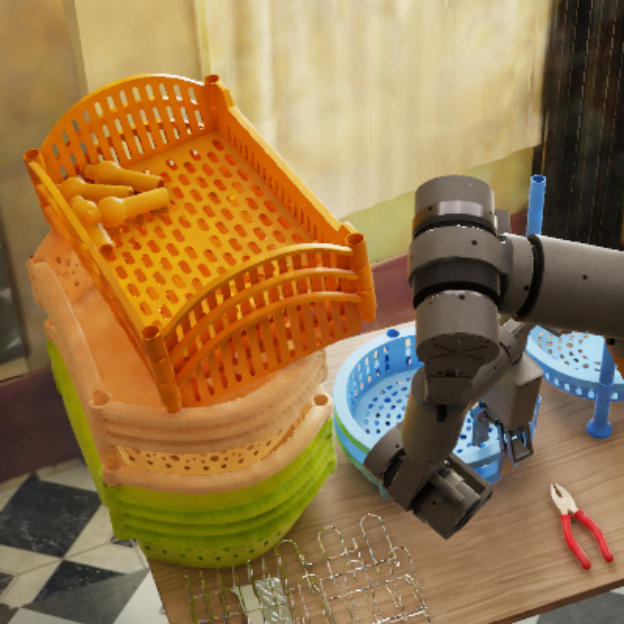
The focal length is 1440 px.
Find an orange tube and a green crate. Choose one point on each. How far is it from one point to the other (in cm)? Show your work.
Orange tube: at (111, 208), depth ~ 188.1 cm
Green crate: at (170, 526), depth ~ 184.2 cm
Gap across the image ~ 41.8 cm
Depth gap = 188.1 - 184.2 = 3.9 cm
Distance = sqrt(gap across the image**2 + depth gap**2) = sqrt(41.8**2 + 3.9**2) = 42.0 cm
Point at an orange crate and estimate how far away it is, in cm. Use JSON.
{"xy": [329, 333], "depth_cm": 183.1}
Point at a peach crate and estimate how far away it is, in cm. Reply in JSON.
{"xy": [124, 428], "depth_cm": 175.9}
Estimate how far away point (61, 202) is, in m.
1.768
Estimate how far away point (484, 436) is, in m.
1.991
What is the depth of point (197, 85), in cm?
200.3
